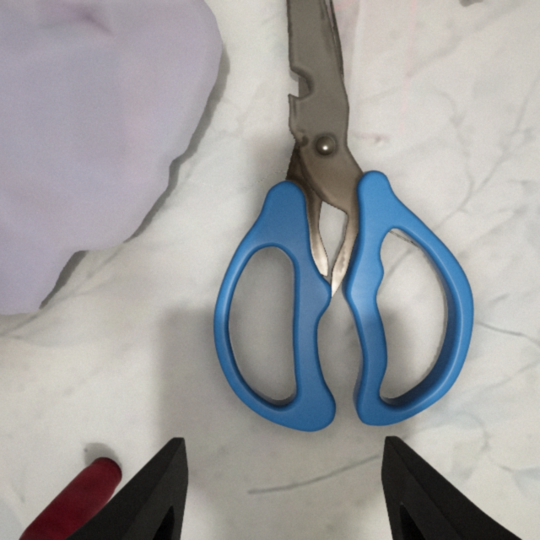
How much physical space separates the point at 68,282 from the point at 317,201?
114 mm

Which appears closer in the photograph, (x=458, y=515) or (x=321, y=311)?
(x=458, y=515)

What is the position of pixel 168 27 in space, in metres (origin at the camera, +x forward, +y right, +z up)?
(0.141, -0.036, 0.085)

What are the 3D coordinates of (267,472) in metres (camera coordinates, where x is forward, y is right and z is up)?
(0.177, -0.001, -0.089)

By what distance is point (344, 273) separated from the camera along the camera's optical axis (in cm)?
16.5

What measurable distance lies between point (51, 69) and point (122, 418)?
0.14m

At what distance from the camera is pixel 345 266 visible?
0.17 metres

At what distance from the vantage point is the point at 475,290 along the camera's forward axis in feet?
0.56

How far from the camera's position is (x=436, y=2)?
0.17 m

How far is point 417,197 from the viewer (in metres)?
0.17

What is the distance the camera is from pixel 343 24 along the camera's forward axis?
171mm

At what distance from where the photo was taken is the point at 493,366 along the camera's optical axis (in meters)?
0.17

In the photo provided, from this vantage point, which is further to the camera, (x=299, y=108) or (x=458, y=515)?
(x=299, y=108)

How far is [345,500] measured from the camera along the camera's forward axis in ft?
0.58

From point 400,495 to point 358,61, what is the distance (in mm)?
161

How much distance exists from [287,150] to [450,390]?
12.5cm

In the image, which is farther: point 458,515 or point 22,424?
point 22,424

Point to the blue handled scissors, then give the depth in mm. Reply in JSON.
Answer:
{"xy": [315, 148], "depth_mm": 163}
